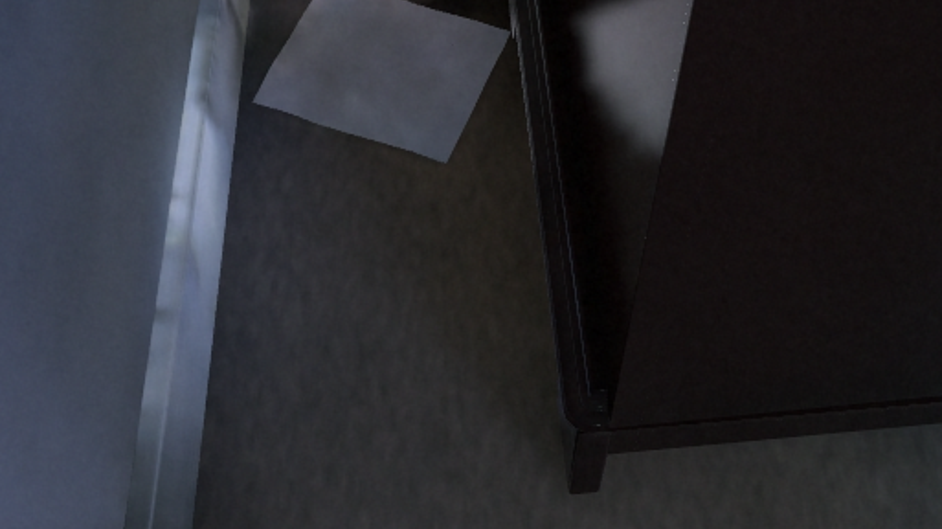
The distance from the camera to the tissue at pixel (390, 48) is 101.1 centimetres.
The tissue at pixel (390, 48) is approximately 17.0 centimetres in width.
